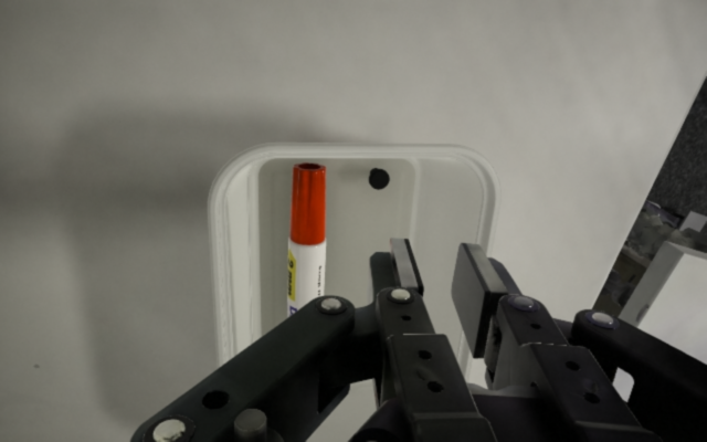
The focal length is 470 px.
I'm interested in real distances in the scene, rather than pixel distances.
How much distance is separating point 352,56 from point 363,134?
36 mm

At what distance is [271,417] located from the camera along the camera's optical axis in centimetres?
9.0

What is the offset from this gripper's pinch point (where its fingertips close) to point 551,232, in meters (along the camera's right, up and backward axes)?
(0.087, 0.009, -0.104)

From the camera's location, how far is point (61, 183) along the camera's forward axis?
0.675 ft

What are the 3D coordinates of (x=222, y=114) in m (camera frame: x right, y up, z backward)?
(-0.058, 0.048, -0.209)

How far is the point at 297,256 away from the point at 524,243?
0.438ft

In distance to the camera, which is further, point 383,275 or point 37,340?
point 37,340

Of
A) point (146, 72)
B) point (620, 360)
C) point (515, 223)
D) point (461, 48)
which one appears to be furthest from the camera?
point (515, 223)

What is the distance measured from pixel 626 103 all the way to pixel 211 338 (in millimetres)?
254

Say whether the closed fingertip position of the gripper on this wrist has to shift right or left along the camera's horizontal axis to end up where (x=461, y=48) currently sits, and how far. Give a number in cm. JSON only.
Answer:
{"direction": "right", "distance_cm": 2.3}

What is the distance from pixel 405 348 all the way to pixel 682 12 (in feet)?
0.817

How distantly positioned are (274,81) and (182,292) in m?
0.114

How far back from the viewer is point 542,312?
117 mm

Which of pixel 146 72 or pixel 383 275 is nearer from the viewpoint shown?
pixel 383 275

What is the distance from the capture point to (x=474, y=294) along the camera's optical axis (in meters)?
0.138

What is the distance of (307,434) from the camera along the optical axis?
106mm

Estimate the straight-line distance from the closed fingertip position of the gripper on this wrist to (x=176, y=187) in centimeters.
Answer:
12.4

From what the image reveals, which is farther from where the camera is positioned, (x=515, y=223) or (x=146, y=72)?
(x=515, y=223)

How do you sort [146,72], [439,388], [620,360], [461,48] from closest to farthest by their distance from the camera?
[439,388] < [620,360] < [146,72] < [461,48]

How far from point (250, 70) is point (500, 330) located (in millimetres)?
152

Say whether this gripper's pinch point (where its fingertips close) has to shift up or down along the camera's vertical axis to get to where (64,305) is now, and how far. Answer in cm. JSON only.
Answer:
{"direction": "down", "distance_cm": 2.5}

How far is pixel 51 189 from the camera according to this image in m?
0.206

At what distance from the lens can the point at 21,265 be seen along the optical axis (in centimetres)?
21.5

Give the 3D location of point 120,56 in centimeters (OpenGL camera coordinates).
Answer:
(-9.6, 6.7, -19.2)

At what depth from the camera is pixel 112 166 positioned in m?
0.207

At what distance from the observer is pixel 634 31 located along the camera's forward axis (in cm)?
23.4

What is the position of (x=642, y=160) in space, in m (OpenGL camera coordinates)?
(0.163, 0.034, -0.265)
